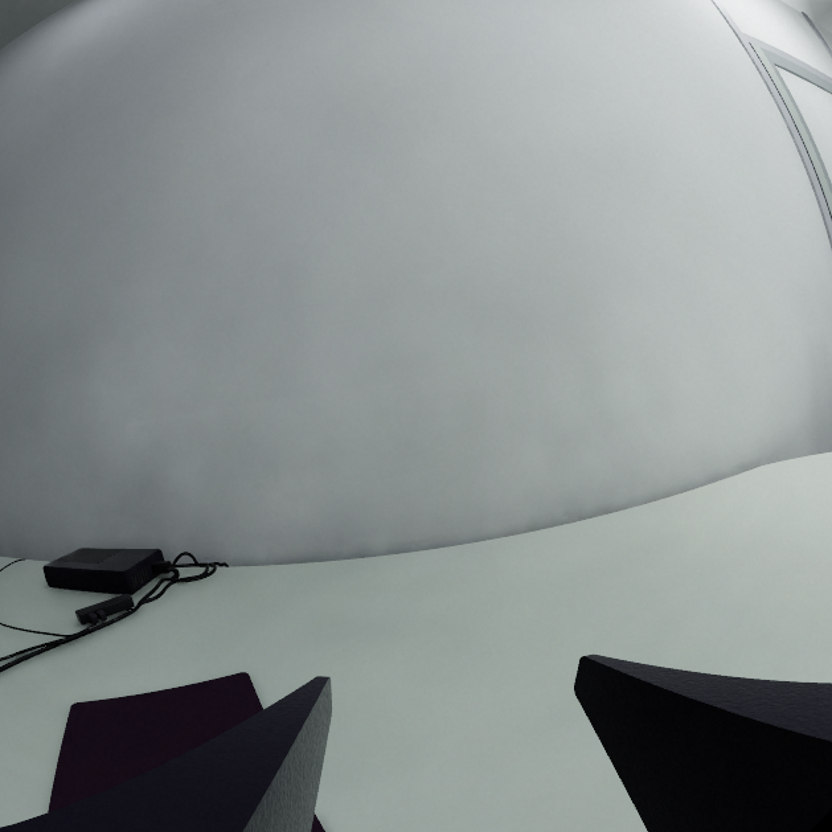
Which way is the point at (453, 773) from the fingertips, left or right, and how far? right 41 millimetres
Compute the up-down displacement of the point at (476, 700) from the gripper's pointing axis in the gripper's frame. down 201 millimetres
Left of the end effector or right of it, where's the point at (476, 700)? right
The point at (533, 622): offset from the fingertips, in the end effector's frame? right 167 millimetres / down 184 millimetres / forward 355 millimetres
